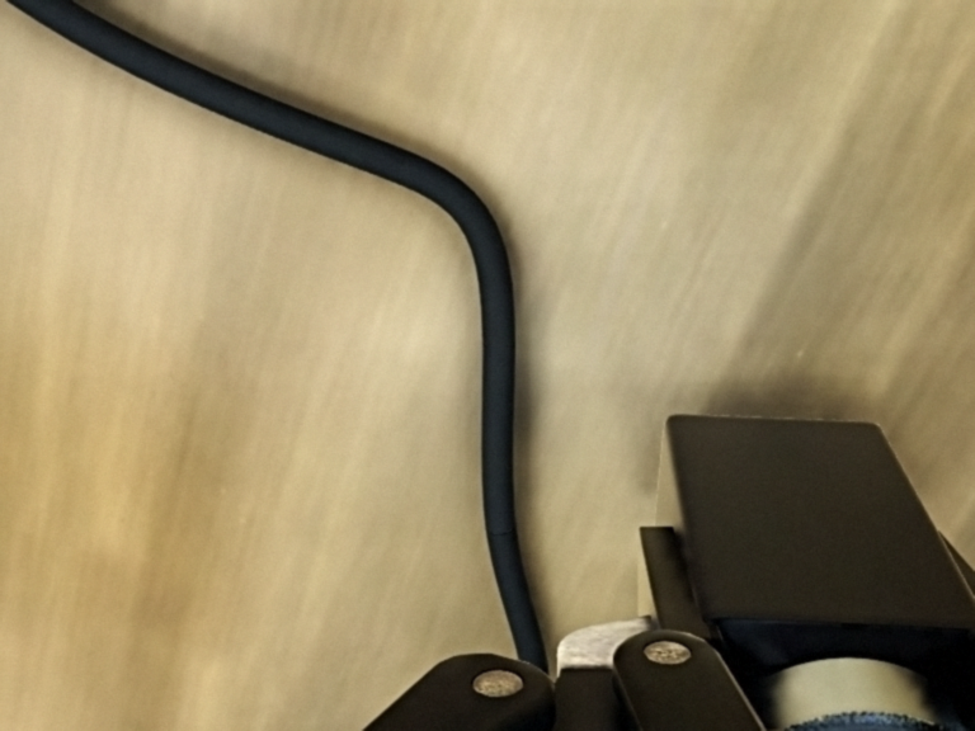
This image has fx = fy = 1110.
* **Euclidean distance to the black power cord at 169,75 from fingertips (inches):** 5
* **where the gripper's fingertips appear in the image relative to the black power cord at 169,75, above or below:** below
